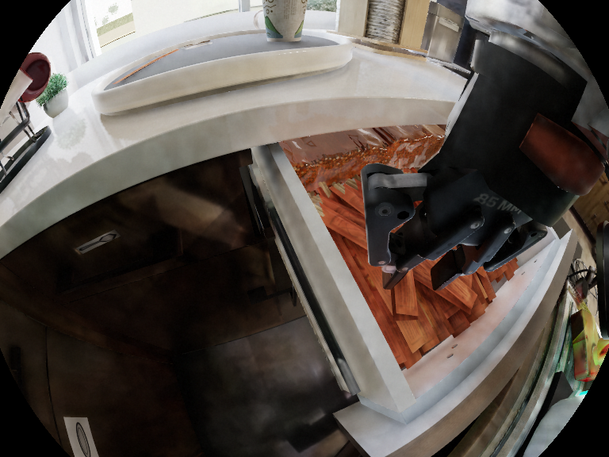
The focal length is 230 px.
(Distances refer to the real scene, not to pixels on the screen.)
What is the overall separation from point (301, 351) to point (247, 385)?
26.2 centimetres

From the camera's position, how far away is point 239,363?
0.76 metres

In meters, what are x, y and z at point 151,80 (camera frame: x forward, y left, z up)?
(0.143, 0.143, 0.138)

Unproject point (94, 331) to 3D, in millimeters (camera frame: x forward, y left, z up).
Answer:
(319, 484, -237)

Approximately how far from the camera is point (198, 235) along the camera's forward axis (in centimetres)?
25.4

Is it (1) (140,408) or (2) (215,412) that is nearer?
(1) (140,408)

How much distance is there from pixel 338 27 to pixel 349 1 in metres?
0.08

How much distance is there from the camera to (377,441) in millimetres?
88

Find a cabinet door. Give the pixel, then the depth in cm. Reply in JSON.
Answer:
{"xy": [200, 310], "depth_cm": 42.0}

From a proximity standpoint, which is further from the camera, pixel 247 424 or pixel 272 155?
pixel 247 424

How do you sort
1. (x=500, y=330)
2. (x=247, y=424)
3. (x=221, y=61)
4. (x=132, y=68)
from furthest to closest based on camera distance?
(x=247, y=424), (x=132, y=68), (x=221, y=61), (x=500, y=330)

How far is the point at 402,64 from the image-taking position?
1.104 feet

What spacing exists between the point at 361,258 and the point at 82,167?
0.29 meters

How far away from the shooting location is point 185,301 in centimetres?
36.8

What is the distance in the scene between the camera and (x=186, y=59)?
0.23 m

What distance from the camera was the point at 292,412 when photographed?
25.59 inches

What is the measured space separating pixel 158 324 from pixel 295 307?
392 mm

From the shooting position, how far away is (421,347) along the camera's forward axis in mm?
186
